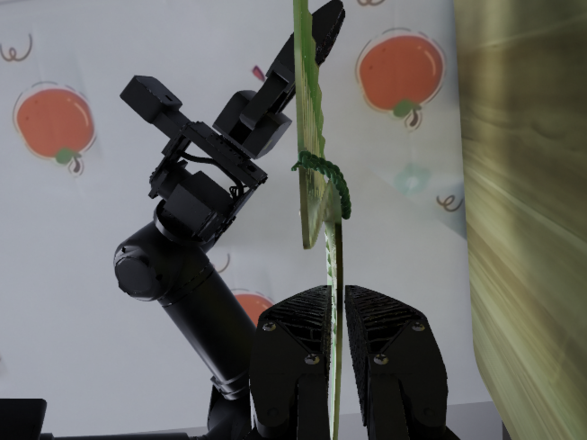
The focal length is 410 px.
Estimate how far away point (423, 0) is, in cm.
49.5
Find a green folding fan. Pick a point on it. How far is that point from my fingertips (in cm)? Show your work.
Where the fingertips would meet: at (338, 293), depth ≈ 20.1 cm
Green folding fan: at (316, 192), depth ≈ 19.4 cm
Ahead = object depth − fingertip depth = 19.4 − 20.1 = -0.7 cm
Right of the fingertips ≈ -1.0 cm
Down from the fingertips ≈ -5.0 cm
Distance = √(ahead² + right² + down²) = √((-0.7)² + (-1.0)² + (-5.0)²) = 5.1 cm
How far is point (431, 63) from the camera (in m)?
0.52
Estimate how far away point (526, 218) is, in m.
0.35
